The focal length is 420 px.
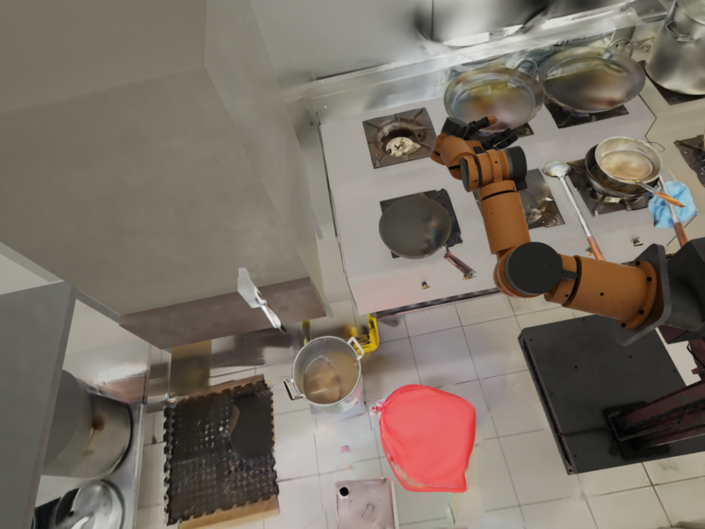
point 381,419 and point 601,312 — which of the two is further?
point 381,419

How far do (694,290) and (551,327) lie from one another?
0.969 m

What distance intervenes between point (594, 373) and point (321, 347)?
1.179 m

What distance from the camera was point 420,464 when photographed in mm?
1673

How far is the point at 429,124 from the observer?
191.8 centimetres

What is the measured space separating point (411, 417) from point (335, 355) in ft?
1.507

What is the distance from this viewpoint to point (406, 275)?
1.731 m

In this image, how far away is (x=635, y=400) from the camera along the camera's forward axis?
5.599 feet

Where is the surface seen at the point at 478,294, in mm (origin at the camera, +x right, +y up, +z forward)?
(685, -163, 2289)

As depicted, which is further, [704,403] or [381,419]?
[381,419]

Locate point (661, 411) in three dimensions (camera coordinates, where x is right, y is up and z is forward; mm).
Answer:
(982, -467, 1344)

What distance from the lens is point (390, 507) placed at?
1.699 metres

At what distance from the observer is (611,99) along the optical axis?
1742mm

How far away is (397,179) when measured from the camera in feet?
6.119

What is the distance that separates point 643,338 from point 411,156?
1268 mm

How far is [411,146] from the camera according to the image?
1974mm

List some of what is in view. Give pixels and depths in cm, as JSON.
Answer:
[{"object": "metal pot", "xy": [338, 384], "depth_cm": 194.8}, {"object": "skimmer", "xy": [616, 163], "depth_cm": 173.7}, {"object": "bucket", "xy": [417, 452], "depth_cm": 169.9}, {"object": "pan", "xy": [408, 233], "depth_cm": 176.8}]

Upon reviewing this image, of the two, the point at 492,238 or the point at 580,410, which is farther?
the point at 580,410
